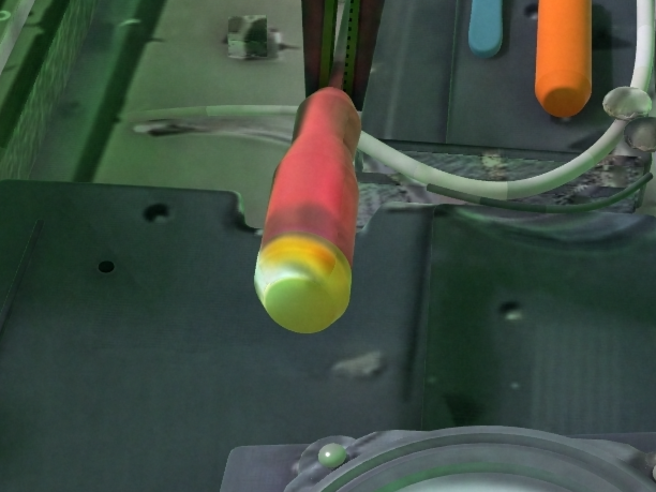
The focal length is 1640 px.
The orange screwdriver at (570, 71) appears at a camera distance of 67.1cm.
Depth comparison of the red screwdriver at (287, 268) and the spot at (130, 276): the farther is the spot at (130, 276).
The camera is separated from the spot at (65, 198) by 63.0cm.
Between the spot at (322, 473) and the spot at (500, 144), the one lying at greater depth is the spot at (500, 144).
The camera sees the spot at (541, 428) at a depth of 53.0cm.
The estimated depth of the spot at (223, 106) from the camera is 71.6cm.
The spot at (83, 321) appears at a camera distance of 57.6cm.
